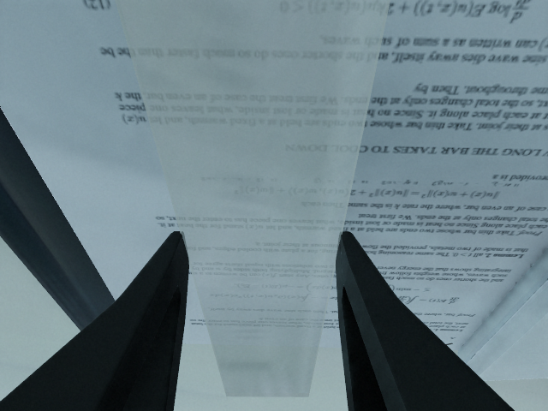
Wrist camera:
The z-distance from the camera to the point at <509, 22> is 105 mm.
From the camera's viewpoint, the farther of the point at <168, 314> and the clear ruler near <290, 86> is the point at <168, 314>.
Along the camera's viewing axis, the point at <376, 130> is 132 mm out.
From the viewpoint of this photo, the point at <441, 211> is 161 mm away.
The point at <141, 275> has a depth from the camera of 112 mm.
The point at <539, 147> is at a depth of 136 mm.
